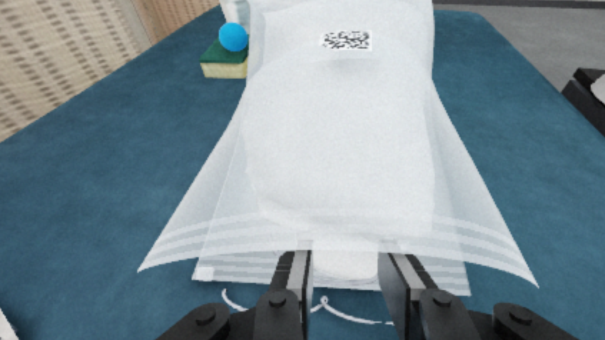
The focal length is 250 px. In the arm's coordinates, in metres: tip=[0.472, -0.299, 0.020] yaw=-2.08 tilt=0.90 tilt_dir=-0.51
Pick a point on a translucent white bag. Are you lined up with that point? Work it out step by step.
Translucent white bag: pixel (301, 103)
Where the gripper would land if lowered straight down: (339, 317)
Offset right in the image ≈ -0.024 m
Offset up in the image ≈ 0.083 m
Image right, in the arm's axes = (cos(yaw), sin(yaw)) = (cos(-2.08), sin(-2.08)) = (-0.487, -0.873)
Image up, in the arm's axes = (-sin(yaw), cos(yaw)) = (0.873, -0.487)
Move = offset right × image right + offset up × image up = -0.024 × (-0.487, -0.873) + 0.083 × (0.873, -0.487) = (0.084, -0.019) m
Goal = tip + move = (0.472, -0.299) + (0.084, -0.019) = (0.556, -0.318) m
Length of the move = √(0.084² + (-0.019)²) = 0.086 m
Lined up (within 0.02 m)? 0.086 ≥ 0.02, so no
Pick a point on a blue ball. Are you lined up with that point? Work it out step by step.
Blue ball: pixel (238, 37)
Where the gripper would land if lowered straight down: (339, 317)
Offset right in the image ≈ -0.145 m
Offset up in the image ≈ 0.353 m
Image right, in the arm's axes = (cos(yaw), sin(yaw)) = (cos(-2.08), sin(-2.08)) = (-0.487, -0.873)
Image up, in the arm's axes = (-sin(yaw), cos(yaw)) = (0.873, -0.487)
Move = offset right × image right + offset up × image up = -0.145 × (-0.487, -0.873) + 0.353 × (0.873, -0.487) = (0.379, -0.045) m
Goal = tip + move = (0.472, -0.299) + (0.379, -0.045) = (0.851, -0.344) m
Length of the move = √(0.379² + (-0.045)²) = 0.382 m
Lined up (within 0.02 m)? 0.382 ≥ 0.02, so no
